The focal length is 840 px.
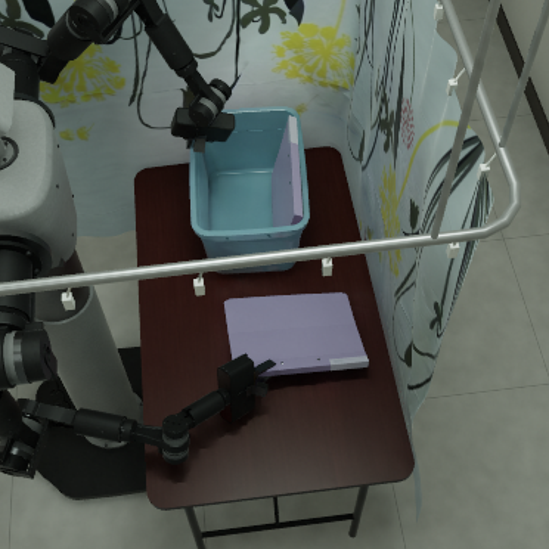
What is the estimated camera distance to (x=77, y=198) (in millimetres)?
2508

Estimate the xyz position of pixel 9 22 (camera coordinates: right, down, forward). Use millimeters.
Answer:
(-618, -587, 1951)

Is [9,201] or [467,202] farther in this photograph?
[9,201]

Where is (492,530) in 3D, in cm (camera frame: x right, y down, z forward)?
(66.8, 78.5, 257.2)

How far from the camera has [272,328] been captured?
2065 millimetres

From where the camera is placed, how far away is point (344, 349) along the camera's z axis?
2021 millimetres

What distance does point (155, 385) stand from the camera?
6.676ft

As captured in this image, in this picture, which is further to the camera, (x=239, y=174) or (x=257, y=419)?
(x=239, y=174)

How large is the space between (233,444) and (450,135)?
0.973 metres

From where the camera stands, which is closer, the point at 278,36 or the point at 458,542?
the point at 278,36

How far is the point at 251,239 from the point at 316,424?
0.465 m

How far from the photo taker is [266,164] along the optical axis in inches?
93.31

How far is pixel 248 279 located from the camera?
2.195 m

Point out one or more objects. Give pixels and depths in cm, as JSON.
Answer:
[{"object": "purple folder", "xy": [318, 331], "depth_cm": 206.5}]

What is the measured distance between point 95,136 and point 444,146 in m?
1.247

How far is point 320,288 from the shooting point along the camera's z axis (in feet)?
7.146

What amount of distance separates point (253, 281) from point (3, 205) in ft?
2.581

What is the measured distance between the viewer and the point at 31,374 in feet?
4.845
